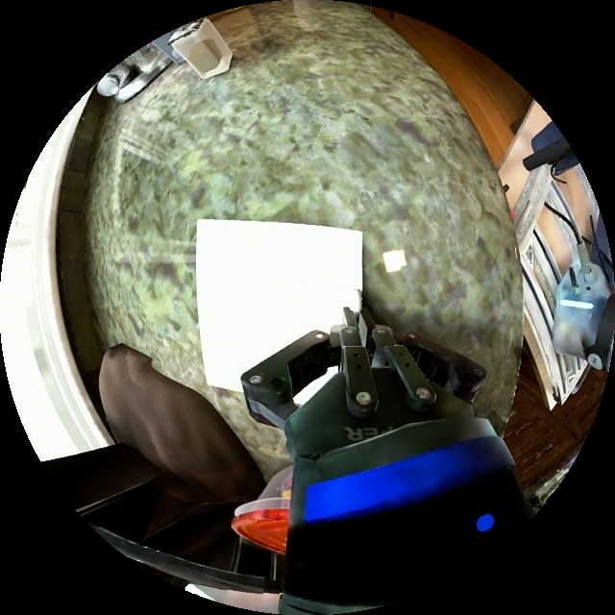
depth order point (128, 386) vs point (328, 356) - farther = point (128, 386)
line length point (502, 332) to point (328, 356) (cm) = 19.5
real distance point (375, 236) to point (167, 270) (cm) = 21.1
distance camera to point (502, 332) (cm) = 15.6
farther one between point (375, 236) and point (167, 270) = point (167, 270)
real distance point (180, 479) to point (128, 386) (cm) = 14.5
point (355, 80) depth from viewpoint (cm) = 13.0
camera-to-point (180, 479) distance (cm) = 18.3
